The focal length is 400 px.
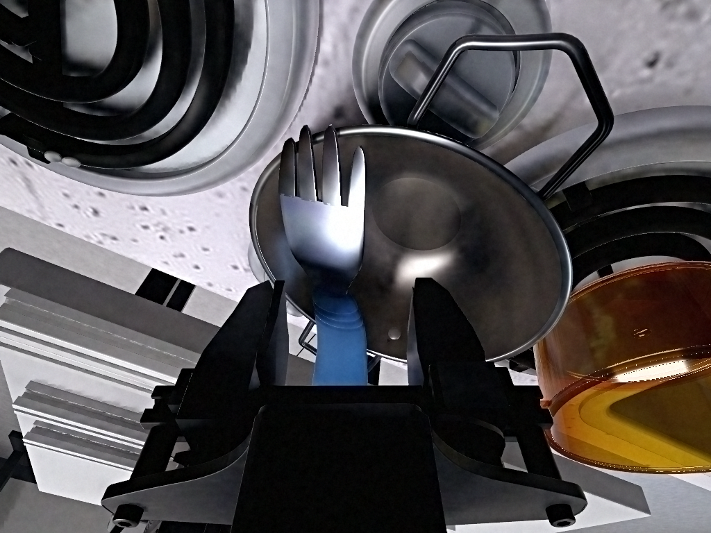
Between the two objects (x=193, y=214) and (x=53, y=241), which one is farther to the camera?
(x=53, y=241)

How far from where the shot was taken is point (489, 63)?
0.101 metres

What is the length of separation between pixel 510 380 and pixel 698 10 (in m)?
0.102

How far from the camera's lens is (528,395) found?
10.0cm

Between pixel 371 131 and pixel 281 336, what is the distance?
6.6 cm

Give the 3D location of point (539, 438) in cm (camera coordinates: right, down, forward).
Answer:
(4.3, 4.0, 9.3)

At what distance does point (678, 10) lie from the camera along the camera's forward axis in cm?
9.8

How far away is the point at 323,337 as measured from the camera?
14.6cm

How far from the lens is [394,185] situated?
0.135 metres

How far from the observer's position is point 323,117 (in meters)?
0.129

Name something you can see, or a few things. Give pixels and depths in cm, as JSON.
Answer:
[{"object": "fork", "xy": [340, 232], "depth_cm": 10.5}]

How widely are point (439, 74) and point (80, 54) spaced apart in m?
0.109

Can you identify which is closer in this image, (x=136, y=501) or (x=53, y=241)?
(x=136, y=501)

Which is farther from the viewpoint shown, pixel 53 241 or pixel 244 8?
pixel 53 241

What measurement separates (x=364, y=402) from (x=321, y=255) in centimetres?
4.2

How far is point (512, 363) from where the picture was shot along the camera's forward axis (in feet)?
0.614

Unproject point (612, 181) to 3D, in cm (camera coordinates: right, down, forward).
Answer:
(8.1, -2.7, 12.6)

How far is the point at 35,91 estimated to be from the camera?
11.3cm
